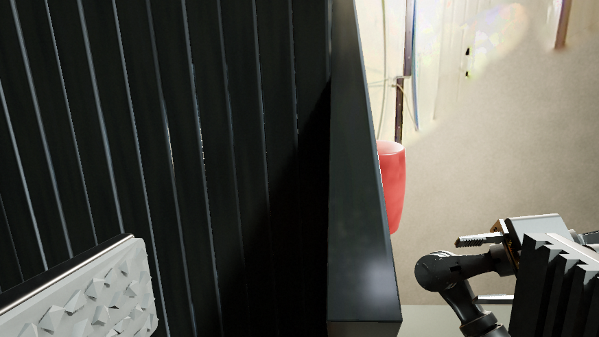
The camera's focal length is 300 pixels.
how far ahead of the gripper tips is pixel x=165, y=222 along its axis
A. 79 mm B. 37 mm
A
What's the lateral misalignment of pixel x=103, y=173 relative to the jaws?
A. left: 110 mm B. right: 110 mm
A
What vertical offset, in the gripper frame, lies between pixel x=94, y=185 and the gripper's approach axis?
up: 4 mm
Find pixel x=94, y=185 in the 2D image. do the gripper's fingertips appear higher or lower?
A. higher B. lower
B
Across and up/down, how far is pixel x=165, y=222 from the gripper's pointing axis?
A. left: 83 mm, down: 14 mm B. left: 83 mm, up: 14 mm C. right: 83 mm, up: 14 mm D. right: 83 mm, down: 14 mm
A
